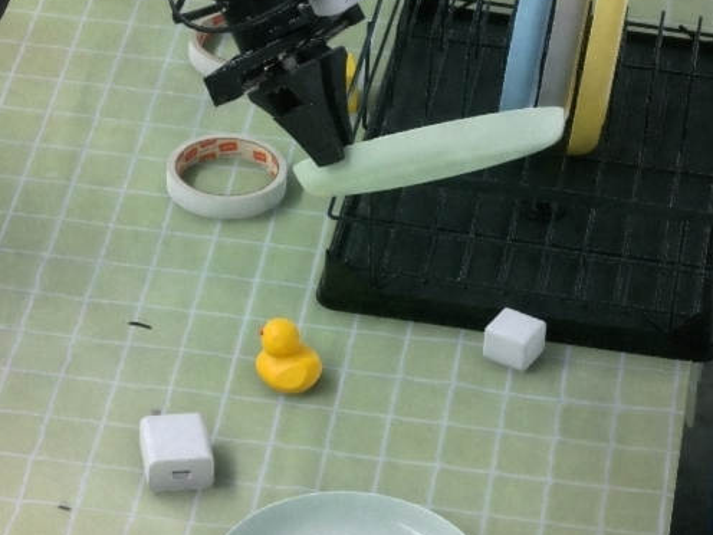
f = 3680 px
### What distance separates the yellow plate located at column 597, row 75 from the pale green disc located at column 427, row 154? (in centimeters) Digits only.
41

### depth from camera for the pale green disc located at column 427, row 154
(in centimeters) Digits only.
236

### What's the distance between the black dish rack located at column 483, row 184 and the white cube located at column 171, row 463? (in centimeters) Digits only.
31

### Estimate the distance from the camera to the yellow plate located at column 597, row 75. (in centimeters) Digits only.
274

